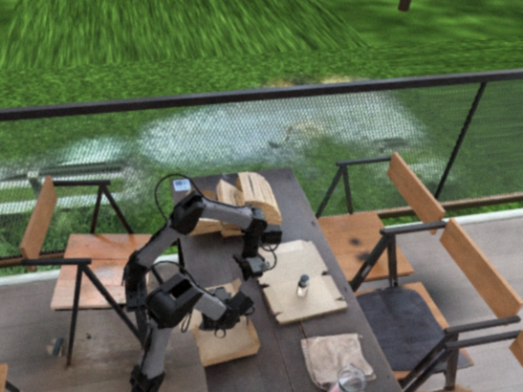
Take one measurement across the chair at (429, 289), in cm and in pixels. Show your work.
Physical span ~ 49.6 cm
Opposite edges: (394, 228), (457, 337)
Span in pixels = sqrt((457 - 394)**2 + (337 - 228)**2) = 126 px
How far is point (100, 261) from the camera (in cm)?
217.2
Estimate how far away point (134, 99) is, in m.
2.02
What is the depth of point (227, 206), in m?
1.53
